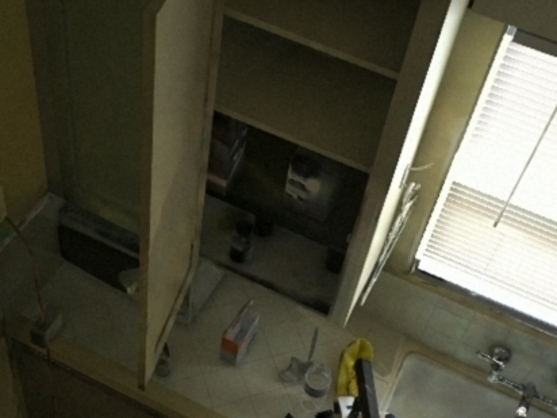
When you look at this photo, can you tell me which of the two, the cabinet door at (168, 152) or the white hanger at (402, 211), is positioned farther away from the camera that took it?
Answer: white hanger
Less than 100 centimetres between the lens and the spot at pixel (262, 209)? True or false?
Answer: False.
Depth to the spot at pixel (426, 30), please. Give it in centimetres.
Answer: 138
So how far is the cabinet door at (168, 152) from the white hanger at (402, 211)? Give it in centimetres.
Answer: 66
